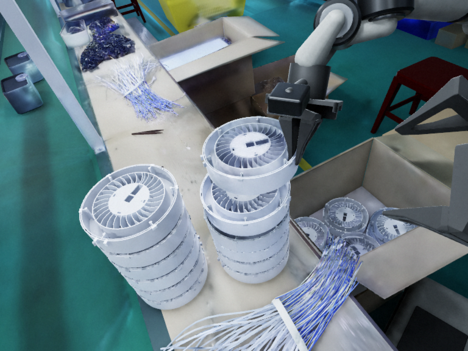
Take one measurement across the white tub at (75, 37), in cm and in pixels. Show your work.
True size ≈ 14.5 cm
Opposite edges: (61, 37), (87, 31)
Apparent size = √((87 − 61)² + (37 − 31)²) = 27 px
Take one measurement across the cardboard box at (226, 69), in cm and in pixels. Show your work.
True size ≈ 48.0 cm
Opposite edges: (207, 23), (239, 99)
Apparent size = √((239 − 207)² + (99 − 23)²) = 82 px
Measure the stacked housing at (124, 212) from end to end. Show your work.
True size ≈ 15.8 cm
Opposite edges: (85, 231), (178, 187)
Apparent size = √((178 − 85)² + (231 − 187)²) = 103 px
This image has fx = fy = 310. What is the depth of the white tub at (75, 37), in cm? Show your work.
Depth = focal length × true size / apparent size = 310 × 14.5 / 27 = 166.5 cm
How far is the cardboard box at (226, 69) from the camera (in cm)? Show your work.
Depth = focal length × true size / apparent size = 310 × 48.0 / 82 = 181.5 cm
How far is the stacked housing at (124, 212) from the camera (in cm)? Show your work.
Depth = focal length × true size / apparent size = 310 × 15.8 / 103 = 47.6 cm
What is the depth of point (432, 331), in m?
0.96
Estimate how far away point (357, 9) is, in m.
0.38
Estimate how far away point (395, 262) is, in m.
0.77
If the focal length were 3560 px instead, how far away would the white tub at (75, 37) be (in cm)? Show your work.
Depth = focal length × true size / apparent size = 3560 × 14.5 / 27 = 1911.9 cm
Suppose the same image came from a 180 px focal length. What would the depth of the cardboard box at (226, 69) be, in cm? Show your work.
Depth = focal length × true size / apparent size = 180 × 48.0 / 82 = 105.4 cm
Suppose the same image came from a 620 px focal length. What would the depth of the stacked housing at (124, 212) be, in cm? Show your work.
Depth = focal length × true size / apparent size = 620 × 15.8 / 103 = 95.1 cm
